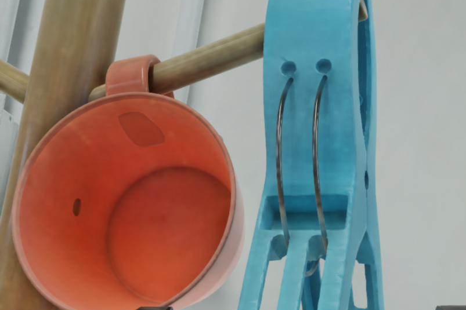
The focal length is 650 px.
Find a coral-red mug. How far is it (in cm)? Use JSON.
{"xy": [152, 214], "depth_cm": 19.8}
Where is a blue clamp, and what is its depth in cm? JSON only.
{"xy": [340, 101], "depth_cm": 14.9}
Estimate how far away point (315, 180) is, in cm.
13.7
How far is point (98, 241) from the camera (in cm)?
19.4
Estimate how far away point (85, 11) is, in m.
0.19
